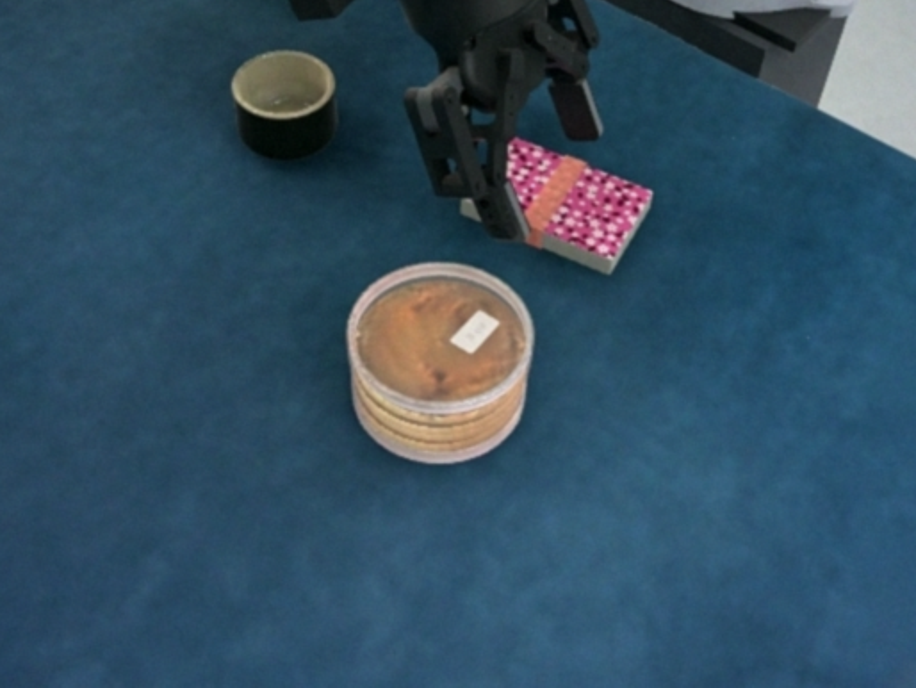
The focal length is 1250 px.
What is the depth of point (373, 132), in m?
0.75
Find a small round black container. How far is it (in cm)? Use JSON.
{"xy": [296, 118], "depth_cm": 69.5}
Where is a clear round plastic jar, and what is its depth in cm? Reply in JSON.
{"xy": [428, 359], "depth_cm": 58.0}
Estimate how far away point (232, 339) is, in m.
0.64
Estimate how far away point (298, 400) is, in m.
0.62
